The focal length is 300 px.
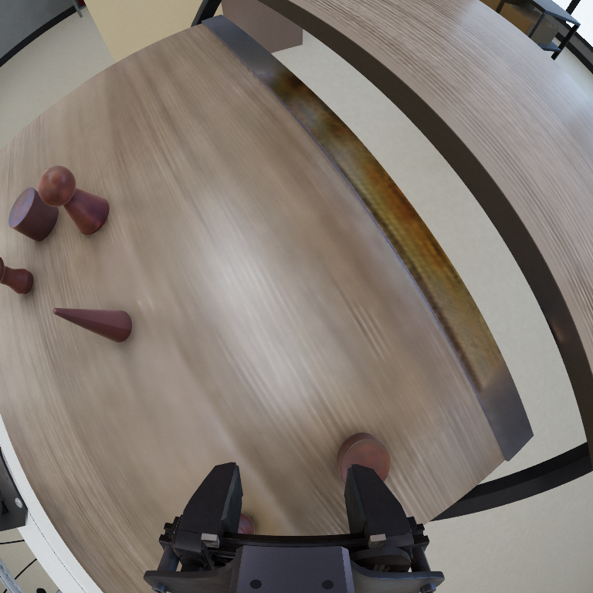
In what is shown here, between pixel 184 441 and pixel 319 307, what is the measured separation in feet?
0.45

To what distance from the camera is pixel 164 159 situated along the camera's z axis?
23.5cm

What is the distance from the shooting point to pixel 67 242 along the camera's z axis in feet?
0.71

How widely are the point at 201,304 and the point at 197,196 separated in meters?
0.09

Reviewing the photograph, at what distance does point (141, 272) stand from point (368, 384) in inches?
7.50

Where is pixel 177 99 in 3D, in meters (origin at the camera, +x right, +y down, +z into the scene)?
(-0.126, -0.208, 0.251)

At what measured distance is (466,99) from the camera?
0.330ft

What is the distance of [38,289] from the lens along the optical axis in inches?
8.22

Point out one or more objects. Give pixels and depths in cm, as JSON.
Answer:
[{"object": "cylinder", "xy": [22, 213], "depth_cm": 18.2}, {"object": "cone", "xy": [116, 326], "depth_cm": 18.5}]

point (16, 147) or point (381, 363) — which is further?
point (16, 147)

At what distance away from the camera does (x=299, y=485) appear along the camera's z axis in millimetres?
184

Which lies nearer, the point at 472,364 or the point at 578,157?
the point at 578,157

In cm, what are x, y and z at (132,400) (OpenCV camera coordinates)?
(-12.4, 7.8, 19.3)

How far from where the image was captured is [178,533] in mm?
76

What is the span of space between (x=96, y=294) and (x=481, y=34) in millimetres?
352

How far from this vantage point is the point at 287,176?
23.1 centimetres

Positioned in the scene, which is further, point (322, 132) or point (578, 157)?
point (322, 132)

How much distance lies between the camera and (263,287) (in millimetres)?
212
